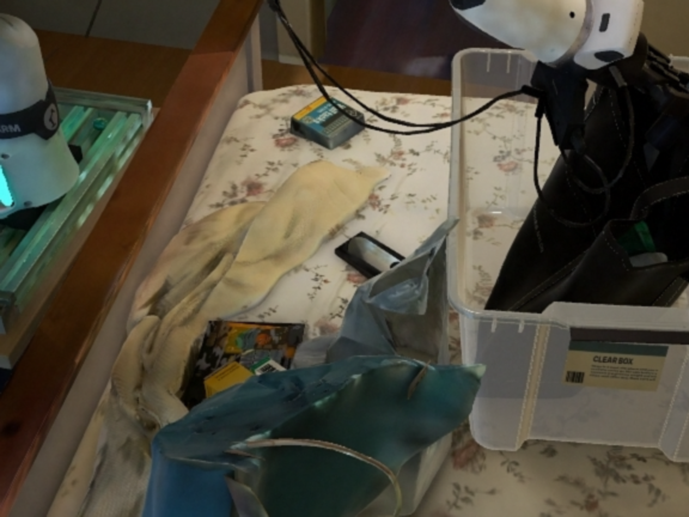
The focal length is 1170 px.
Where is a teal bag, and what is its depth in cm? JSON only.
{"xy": [250, 444], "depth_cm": 100.2}
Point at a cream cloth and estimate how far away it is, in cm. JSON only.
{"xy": [266, 241], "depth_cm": 161.5}
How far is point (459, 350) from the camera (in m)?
1.533
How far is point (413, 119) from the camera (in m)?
1.907
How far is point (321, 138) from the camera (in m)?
1.820
